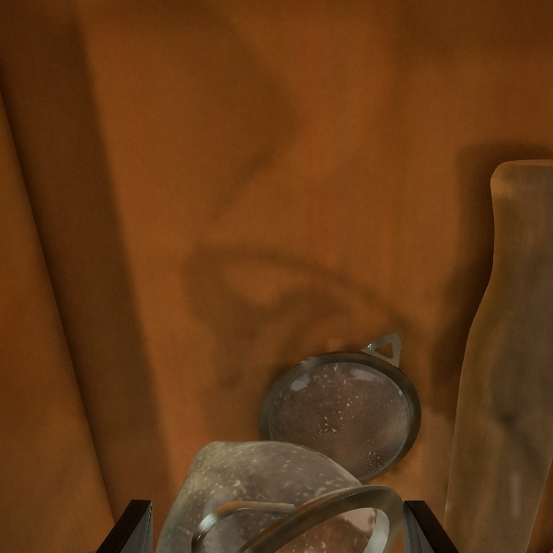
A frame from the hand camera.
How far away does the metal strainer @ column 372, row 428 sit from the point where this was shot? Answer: roughly 18.3 centimeters
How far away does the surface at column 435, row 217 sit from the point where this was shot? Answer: roughly 16.9 centimeters
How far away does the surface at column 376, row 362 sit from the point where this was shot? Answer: roughly 18.7 centimeters
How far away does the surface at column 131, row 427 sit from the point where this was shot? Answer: roughly 20.2 centimeters
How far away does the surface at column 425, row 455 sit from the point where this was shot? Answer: roughly 20.7 centimeters
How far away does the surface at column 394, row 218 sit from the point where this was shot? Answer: roughly 16.9 centimeters
